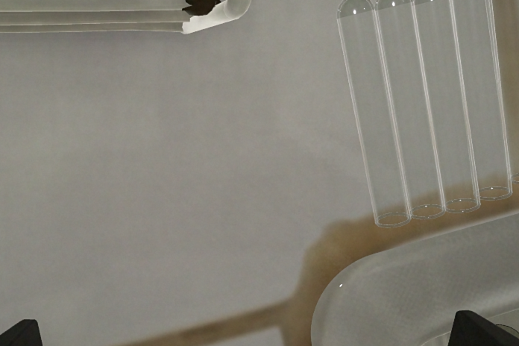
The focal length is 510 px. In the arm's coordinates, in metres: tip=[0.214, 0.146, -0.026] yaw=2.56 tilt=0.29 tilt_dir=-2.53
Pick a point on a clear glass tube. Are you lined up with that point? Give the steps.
Clear glass tube: pixel (380, 151)
Going straight down, the gripper lands at: (220, 246)
Error right in the image ≈ 0.048 m
Error up in the image ≈ 0.032 m
Image right, in the arm's axes = (cos(yaw), sin(yaw)) = (cos(2.56), sin(2.56)) = (-0.836, 0.549)
Image up, in the arm's axes = (-sin(yaw), cos(yaw)) = (-0.549, -0.836)
Move = error right * image right + error up * image up = 0.048 * (-0.836, 0.549) + 0.032 * (-0.549, -0.836) = (-0.058, 0.000) m
New position = tip + move = (0.214, 0.146) + (-0.058, 0.000) = (0.156, 0.146) m
Length of the move = sqrt((-0.058)^2 + 0.000^2) = 0.058 m
Lined up (within 0.02 m)? 0.058 >= 0.02, so no
